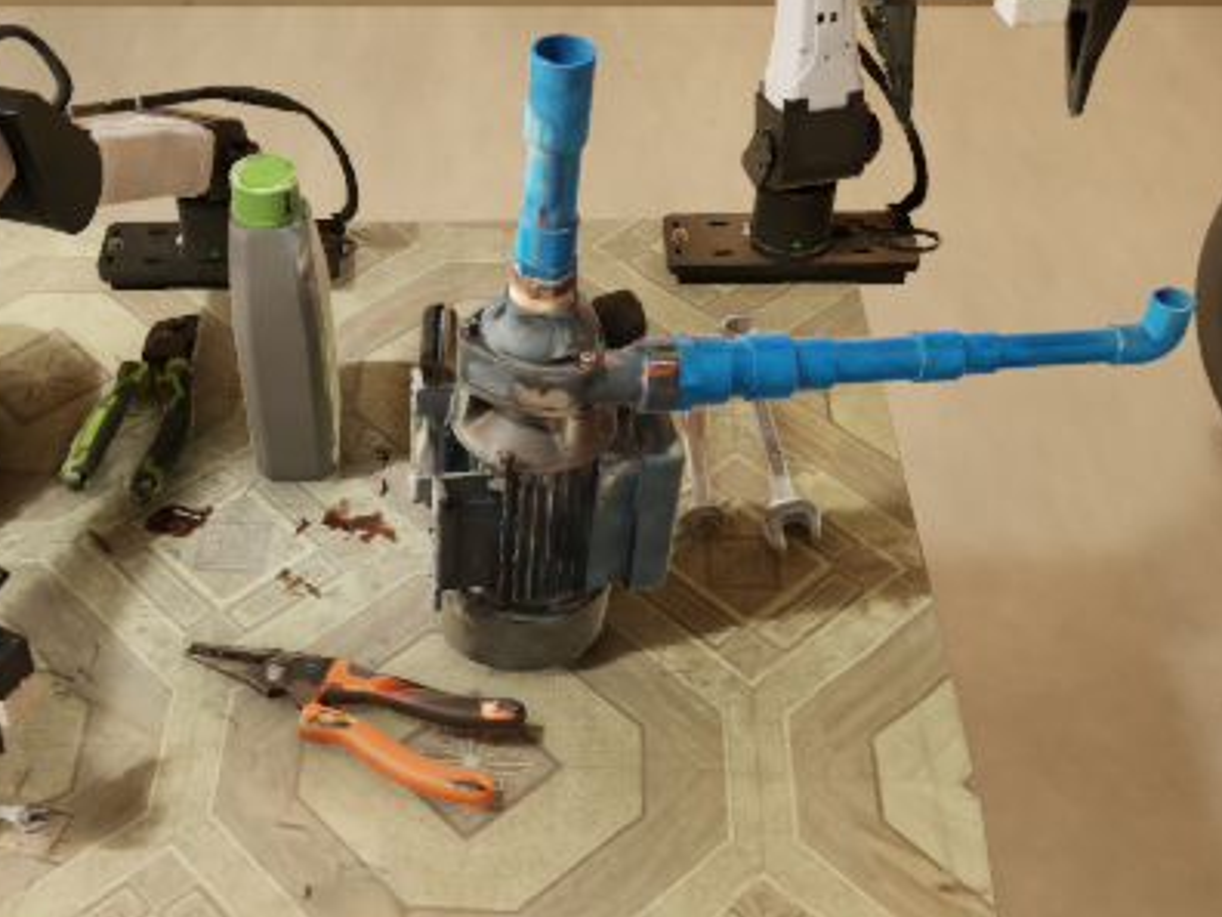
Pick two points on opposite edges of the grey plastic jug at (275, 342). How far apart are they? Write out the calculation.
True span: about 6.3 cm
Opposite edges: (238, 346), (332, 337)
Apparent span = sqrt((332 - 238)^2 + (346 - 337)^2) = 94 px
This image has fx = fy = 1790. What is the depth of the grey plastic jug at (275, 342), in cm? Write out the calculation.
Distance from the camera = focal length * true span / apparent span = 1790 * 6.3 / 94 = 120.0 cm
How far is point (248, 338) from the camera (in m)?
1.18
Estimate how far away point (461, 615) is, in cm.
113.1
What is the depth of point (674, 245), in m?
1.44
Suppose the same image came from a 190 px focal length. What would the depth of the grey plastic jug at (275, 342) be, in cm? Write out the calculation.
Distance from the camera = focal length * true span / apparent span = 190 * 6.3 / 94 = 12.7 cm
